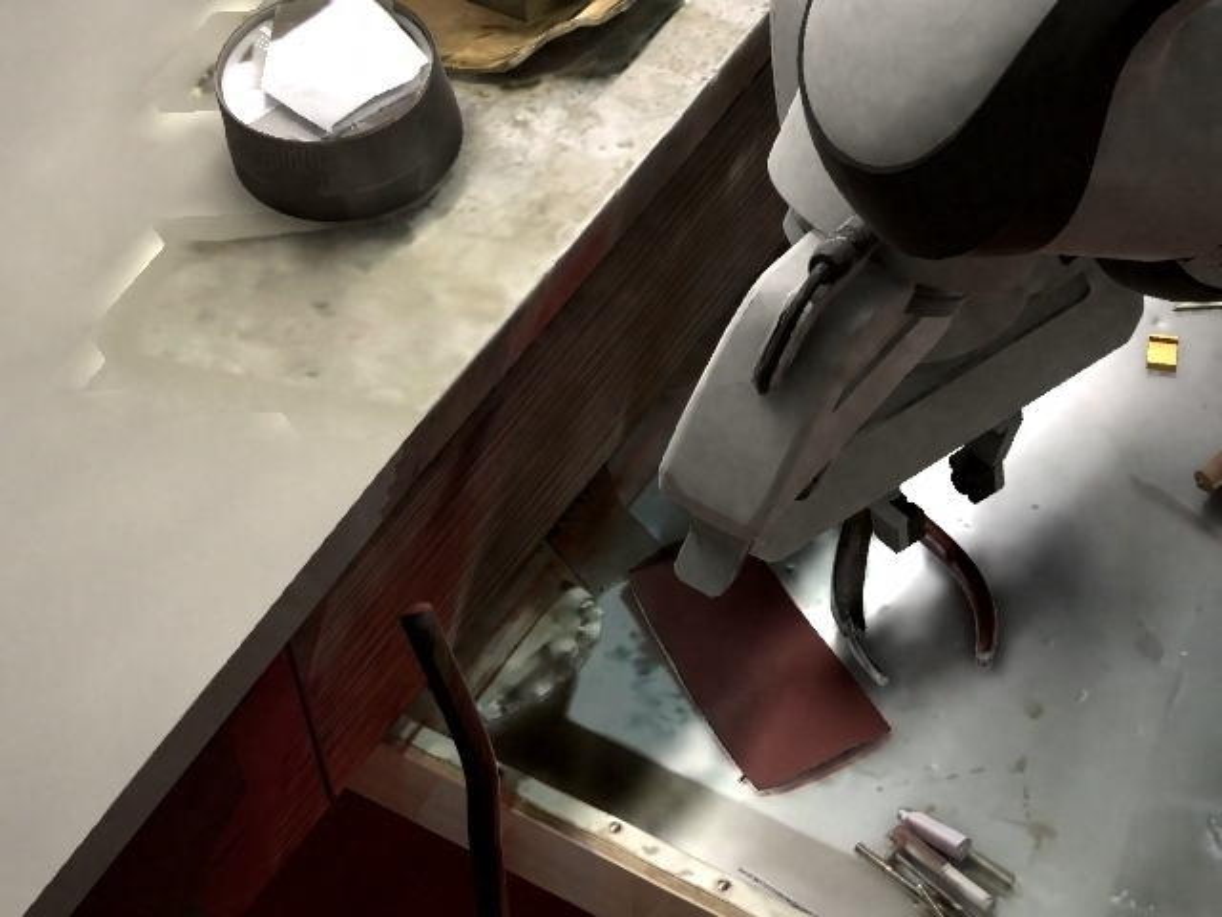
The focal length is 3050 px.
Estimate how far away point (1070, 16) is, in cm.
72.5
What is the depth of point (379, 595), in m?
1.112
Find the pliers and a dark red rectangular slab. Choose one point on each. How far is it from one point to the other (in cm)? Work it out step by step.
Pliers: at (852, 627), depth: about 125.1 cm
Dark red rectangular slab: at (814, 705), depth: about 123.3 cm
Offset across the image: about 3.5 cm
Depth offset = 125.1 - 123.3 = 1.8 cm
Total distance = sqrt(offset across the image^2 + depth offset^2) = sqrt(3.5^2 + 1.8^2) = 3.9 cm
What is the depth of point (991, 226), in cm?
75.6
